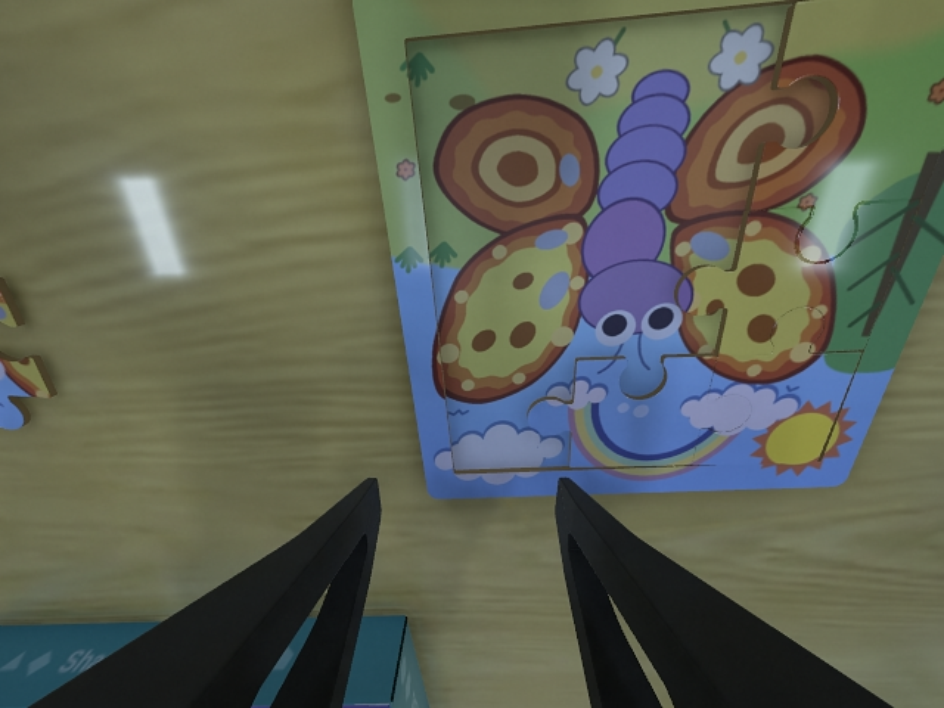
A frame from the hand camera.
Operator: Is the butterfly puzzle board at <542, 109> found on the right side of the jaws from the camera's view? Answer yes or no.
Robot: Yes.
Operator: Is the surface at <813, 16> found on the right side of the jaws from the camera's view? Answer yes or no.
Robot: Yes.
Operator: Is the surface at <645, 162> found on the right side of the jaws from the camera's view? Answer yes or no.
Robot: Yes.
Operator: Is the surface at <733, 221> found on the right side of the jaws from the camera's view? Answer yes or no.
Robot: Yes.
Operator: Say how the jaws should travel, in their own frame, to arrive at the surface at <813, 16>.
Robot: It's 75 mm right, 117 mm up and 19 mm forward in the gripper's frame.
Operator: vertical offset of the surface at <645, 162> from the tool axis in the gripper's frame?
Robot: Go 89 mm up.
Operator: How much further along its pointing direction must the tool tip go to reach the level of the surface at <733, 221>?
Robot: 22 mm from the fingertips.
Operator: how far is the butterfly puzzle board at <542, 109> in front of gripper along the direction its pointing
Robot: Approx. 23 mm.
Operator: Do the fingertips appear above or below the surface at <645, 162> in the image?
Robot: The fingertips appear below the surface at <645, 162> in the image.
